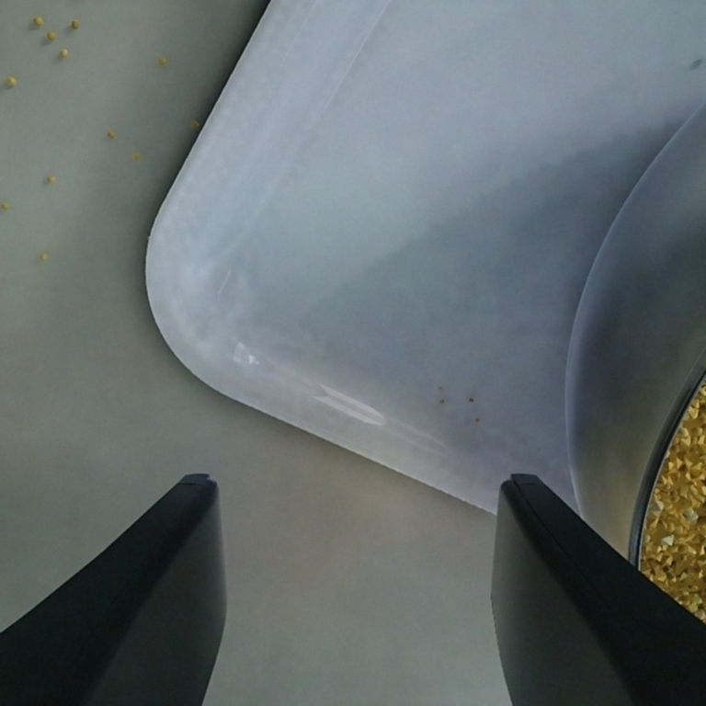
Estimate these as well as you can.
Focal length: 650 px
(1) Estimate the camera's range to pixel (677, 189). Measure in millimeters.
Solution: The camera is 92 mm from pixel (677, 189).
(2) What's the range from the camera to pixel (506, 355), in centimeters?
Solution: Pixel (506, 355) sits about 16.5 cm away.
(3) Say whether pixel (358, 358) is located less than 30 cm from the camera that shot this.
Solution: yes
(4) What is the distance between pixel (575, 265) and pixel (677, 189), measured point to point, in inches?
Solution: Straight line: 2.5 in.
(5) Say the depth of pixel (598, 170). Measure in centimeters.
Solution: Somewhere near 14.3 cm.
